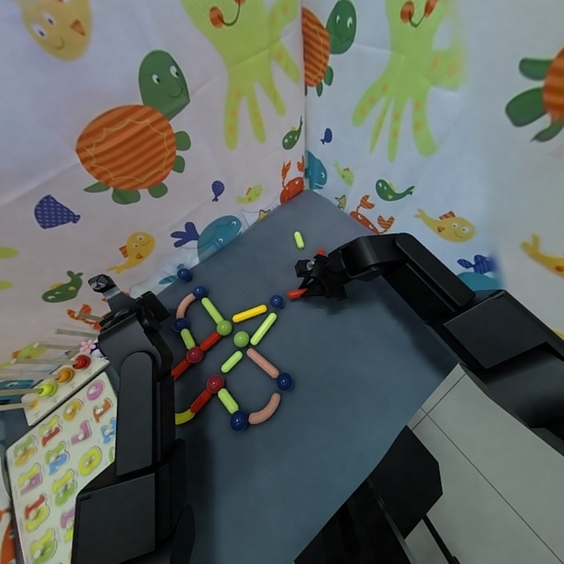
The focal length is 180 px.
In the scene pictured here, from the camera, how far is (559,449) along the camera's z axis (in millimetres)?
189

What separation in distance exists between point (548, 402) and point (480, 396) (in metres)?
1.092

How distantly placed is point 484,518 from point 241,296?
1.394 meters

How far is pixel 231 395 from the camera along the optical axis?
406 millimetres

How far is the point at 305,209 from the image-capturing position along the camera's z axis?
1.972 ft

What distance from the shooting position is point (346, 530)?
405 millimetres

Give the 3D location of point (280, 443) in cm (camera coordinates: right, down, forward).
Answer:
(-0.2, 32.0, 36.3)

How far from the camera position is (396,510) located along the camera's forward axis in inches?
25.53

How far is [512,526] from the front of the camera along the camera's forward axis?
30.06 inches

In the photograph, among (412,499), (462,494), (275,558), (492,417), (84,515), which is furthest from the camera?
(492,417)

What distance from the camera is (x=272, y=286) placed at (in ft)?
1.647

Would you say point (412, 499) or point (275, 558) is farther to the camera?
point (412, 499)

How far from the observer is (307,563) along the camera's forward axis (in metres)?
0.619

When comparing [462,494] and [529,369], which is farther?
[462,494]

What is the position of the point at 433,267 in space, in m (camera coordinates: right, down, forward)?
(0.250, -0.024, 0.302)

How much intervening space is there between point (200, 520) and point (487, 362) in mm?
545

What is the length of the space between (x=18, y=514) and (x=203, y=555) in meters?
0.377
